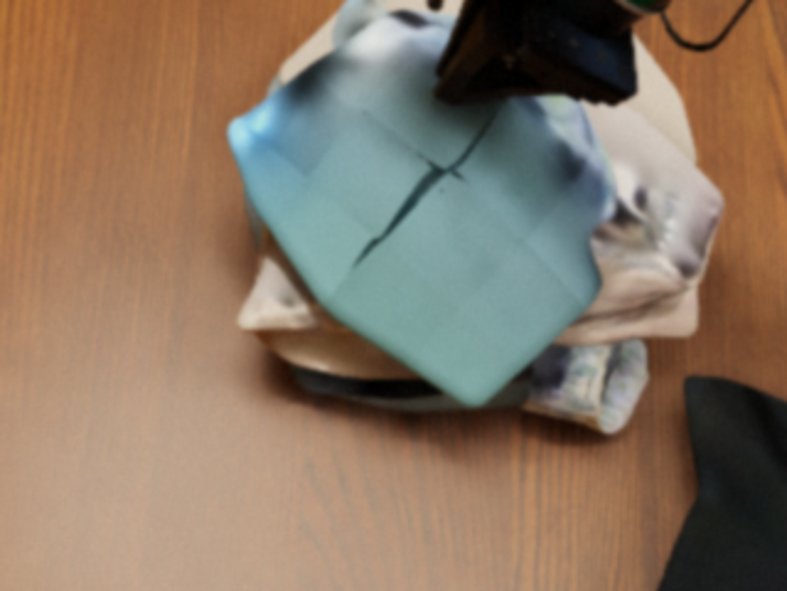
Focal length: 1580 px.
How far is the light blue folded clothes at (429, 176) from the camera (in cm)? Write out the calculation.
Physical size ≈ 19.7 cm
Endpoints: (337, 48), (550, 342)
Apparent size = sqrt((550 - 337)^2 + (342 - 48)^2) = 363 px
Depth = focal length * physical size / apparent size = 1580 * 19.7 / 363 = 85.7 cm
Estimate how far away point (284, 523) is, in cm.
90.4
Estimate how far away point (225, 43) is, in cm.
107.8
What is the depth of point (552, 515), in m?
0.897
